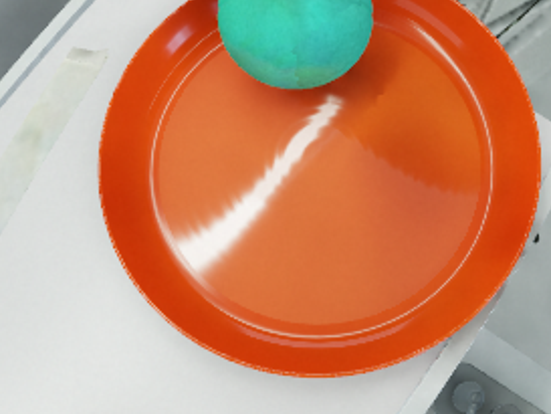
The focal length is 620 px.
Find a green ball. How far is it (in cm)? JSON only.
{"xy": [317, 25], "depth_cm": 22.2}
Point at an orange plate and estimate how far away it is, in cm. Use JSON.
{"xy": [287, 237], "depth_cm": 24.7}
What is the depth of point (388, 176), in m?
0.25
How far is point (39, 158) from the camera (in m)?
0.29
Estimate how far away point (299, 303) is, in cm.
23.8
